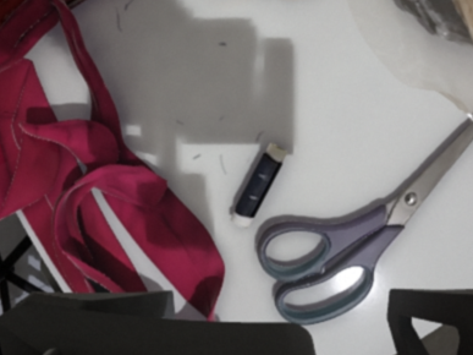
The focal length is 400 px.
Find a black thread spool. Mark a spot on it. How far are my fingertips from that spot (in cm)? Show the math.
Where the fingertips would meet: at (282, 307), depth ~ 15.3 cm
Black thread spool: at (251, 207), depth ~ 26.7 cm
Ahead = object depth - fingertip depth = 26.7 - 15.3 = 11.4 cm
Right of the fingertips ~ -1.7 cm
Down from the fingertips ~ -2.5 cm
Straight-line distance = sqrt(ahead**2 + right**2 + down**2) = sqrt(11.4**2 + (-1.7)**2 + (-2.5)**2) = 11.8 cm
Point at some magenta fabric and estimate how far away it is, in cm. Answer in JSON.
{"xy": [1, 127], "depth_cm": 27.6}
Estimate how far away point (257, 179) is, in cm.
26.6
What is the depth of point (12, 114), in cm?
27.5
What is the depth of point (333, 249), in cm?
27.2
